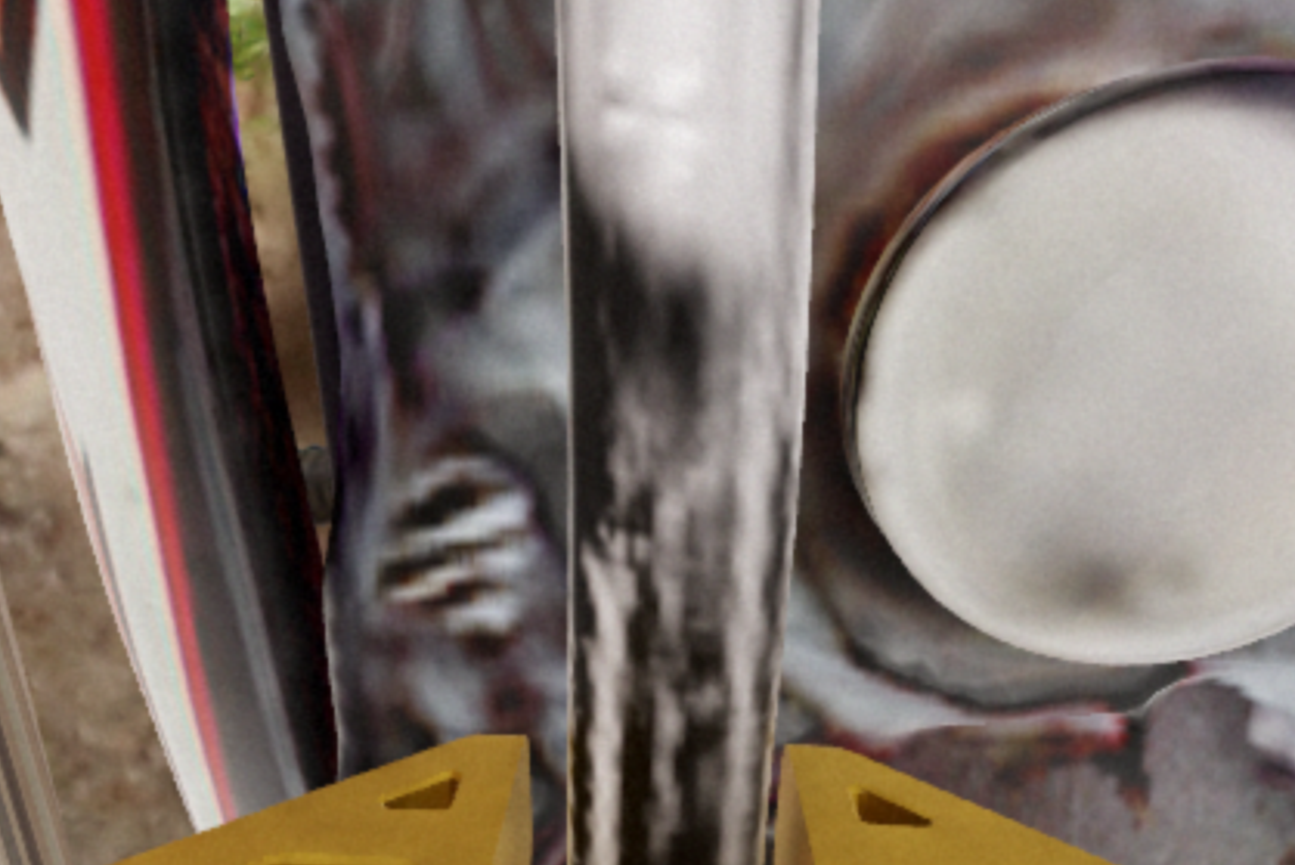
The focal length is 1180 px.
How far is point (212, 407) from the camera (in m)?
0.135
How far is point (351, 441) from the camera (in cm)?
13.9
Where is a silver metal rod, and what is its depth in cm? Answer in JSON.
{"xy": [695, 63], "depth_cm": 6.7}
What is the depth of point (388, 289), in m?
0.131
